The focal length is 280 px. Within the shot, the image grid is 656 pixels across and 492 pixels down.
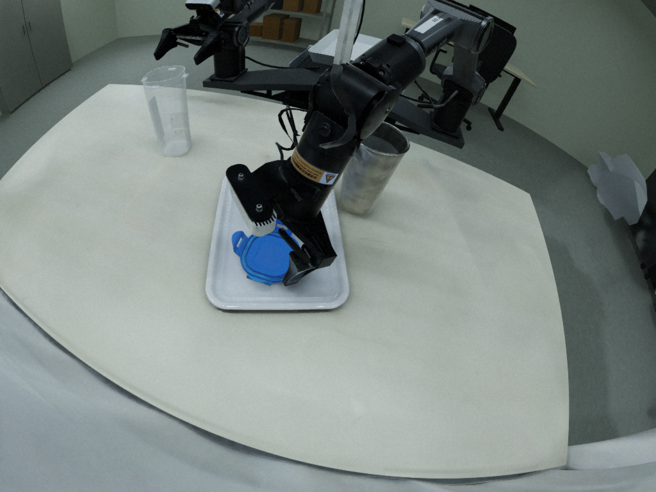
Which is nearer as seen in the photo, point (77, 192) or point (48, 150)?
point (77, 192)

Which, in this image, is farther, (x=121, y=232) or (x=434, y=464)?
(x=121, y=232)

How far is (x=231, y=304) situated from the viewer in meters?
0.34

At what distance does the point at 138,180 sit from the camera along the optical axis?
437mm

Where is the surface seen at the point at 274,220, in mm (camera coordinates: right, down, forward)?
(-49, -23, 254)

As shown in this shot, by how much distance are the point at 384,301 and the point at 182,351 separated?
0.28 metres

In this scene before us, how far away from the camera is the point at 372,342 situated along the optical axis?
355 mm

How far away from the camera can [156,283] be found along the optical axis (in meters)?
0.34

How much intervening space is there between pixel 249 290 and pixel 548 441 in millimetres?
544

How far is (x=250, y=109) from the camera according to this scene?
0.62 metres

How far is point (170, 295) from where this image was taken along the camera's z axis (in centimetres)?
33.9

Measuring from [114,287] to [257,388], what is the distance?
0.25m

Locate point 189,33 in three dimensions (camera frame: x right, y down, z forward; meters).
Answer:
(-0.303, -0.464, 0.444)

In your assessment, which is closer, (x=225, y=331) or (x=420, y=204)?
(x=225, y=331)

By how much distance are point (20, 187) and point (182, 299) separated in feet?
1.87

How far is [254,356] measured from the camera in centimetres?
31.8

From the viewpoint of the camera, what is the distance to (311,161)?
0.27 m
